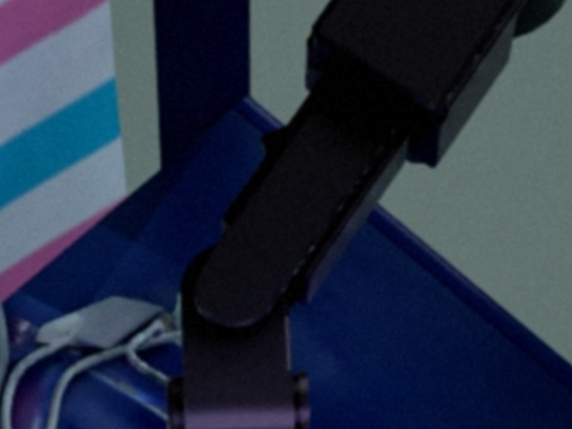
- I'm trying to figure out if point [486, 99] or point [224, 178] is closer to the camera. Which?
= point [224, 178]
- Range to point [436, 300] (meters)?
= 2.32
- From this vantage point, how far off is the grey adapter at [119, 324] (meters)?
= 2.30
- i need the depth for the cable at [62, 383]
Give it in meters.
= 2.28
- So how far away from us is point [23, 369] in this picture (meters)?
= 2.28
